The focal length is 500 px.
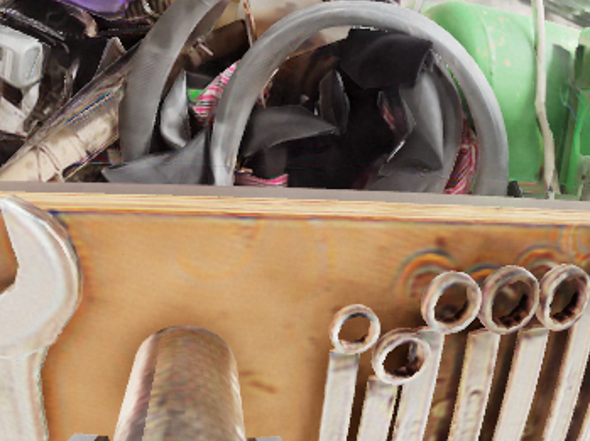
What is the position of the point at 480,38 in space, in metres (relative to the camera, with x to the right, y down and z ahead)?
(0.324, -0.302, 0.781)

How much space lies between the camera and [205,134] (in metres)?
0.797

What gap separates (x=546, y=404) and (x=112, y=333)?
0.148 metres

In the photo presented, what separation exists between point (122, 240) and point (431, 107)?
0.689 meters

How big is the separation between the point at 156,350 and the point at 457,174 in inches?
30.51

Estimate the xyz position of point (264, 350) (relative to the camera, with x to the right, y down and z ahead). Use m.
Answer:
(-0.008, 0.035, 0.134)

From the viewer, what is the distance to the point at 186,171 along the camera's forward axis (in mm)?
800

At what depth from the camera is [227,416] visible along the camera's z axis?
98 millimetres

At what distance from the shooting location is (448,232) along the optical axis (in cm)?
13.2

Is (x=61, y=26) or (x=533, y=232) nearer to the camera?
(x=533, y=232)

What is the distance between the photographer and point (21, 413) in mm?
121

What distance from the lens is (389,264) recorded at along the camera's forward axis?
0.433ft

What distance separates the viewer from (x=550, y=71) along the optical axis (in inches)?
31.26

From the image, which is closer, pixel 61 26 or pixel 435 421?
pixel 435 421

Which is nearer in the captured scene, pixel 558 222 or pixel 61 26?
pixel 558 222

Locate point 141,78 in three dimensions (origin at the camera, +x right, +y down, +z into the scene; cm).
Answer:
(-25.3, -24.0, 79.3)

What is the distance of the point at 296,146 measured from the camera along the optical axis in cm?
85.0

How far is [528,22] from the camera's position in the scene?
2.751ft

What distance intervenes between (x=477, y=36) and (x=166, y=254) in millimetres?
812

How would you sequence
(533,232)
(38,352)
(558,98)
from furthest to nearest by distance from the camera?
1. (558,98)
2. (533,232)
3. (38,352)

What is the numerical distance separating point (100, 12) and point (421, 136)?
61.2 cm

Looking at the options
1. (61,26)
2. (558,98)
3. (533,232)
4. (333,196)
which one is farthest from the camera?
(61,26)

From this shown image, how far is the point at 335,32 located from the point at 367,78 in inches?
19.19
